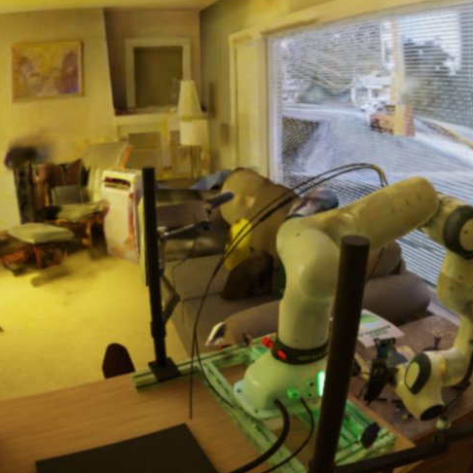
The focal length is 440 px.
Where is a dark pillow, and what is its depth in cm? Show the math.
Pixel: (238, 281)
Edges: (229, 273), (272, 277)
Size in the image = sqrt((272 - 229)^2 + (277 - 273)^2) = 43 px
True size ≈ 22.4 cm
Distance = focal length * true size / size in the image = 440 * 22.4 / 43 = 229.2 cm
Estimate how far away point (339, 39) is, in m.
2.456
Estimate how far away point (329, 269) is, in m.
0.756
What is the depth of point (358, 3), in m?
2.168
